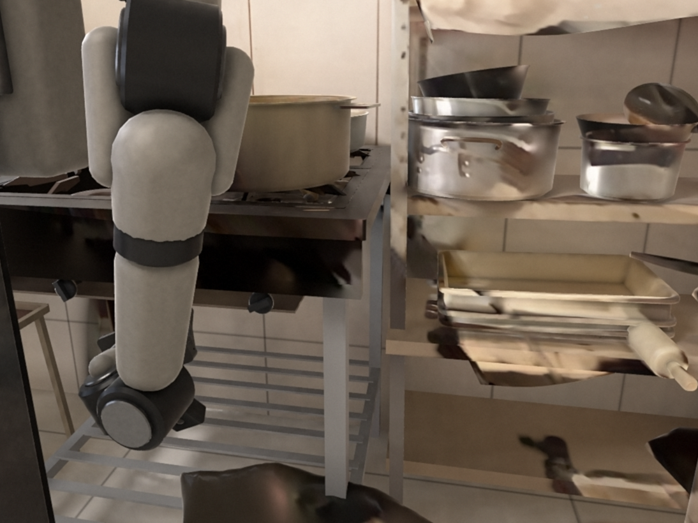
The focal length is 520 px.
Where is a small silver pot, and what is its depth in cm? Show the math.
Pixel: (642, 175)
Opposite edges: (632, 201), (634, 142)
Apparent size = sqrt((634 - 632)^2 + (201 - 142)^2) = 59 px
Real size ≈ 11.1 cm
Depth = focal length * real size / apparent size = 520 * 11.1 / 59 = 97.8 cm
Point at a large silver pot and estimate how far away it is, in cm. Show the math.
Pixel: (454, 166)
Opposite edges: (486, 116), (486, 200)
Apparent size = 200 - 116 = 84 px
Real size ≈ 15.3 cm
Depth = focal length * real size / apparent size = 520 * 15.3 / 84 = 94.7 cm
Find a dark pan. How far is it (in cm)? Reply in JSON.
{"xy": [678, 109], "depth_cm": 94.3}
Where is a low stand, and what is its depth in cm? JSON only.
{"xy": [30, 311], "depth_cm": 129.4}
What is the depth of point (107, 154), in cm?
34.7
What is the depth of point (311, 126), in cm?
73.4
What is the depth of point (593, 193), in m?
1.006
